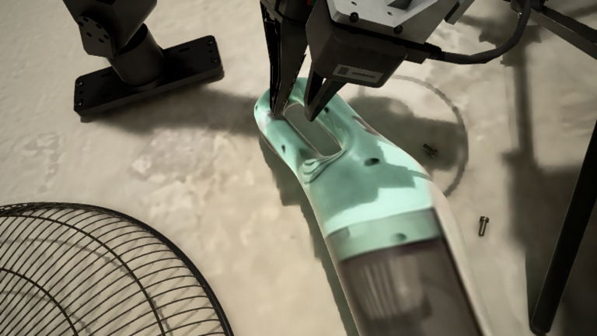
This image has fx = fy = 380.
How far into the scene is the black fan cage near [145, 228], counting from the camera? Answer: 40.0 cm.
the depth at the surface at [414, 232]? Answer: 27.0 cm.
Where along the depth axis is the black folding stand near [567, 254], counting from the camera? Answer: 26.9 cm.
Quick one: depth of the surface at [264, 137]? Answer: 38.5 cm.
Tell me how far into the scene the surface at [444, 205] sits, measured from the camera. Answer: 29.9 cm.
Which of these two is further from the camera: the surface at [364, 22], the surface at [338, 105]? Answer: The surface at [338, 105].
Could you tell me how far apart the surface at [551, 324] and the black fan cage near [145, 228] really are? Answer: 37.5 cm.
